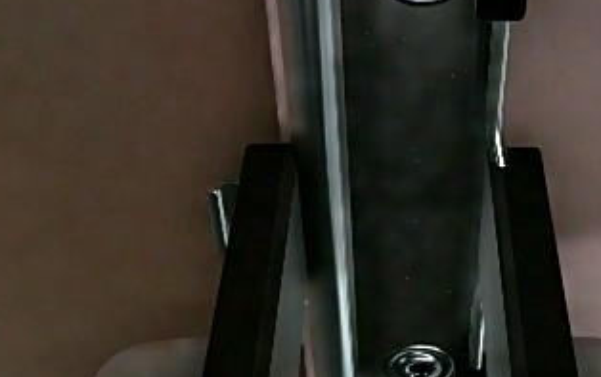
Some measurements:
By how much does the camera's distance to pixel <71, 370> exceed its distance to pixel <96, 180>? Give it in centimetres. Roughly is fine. 3 cm.
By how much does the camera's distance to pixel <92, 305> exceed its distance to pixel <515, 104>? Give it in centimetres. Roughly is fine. 4 cm.
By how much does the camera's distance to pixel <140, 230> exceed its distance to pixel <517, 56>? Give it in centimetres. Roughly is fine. 3 cm.
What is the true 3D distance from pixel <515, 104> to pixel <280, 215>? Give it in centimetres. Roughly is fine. Approximately 3 cm.
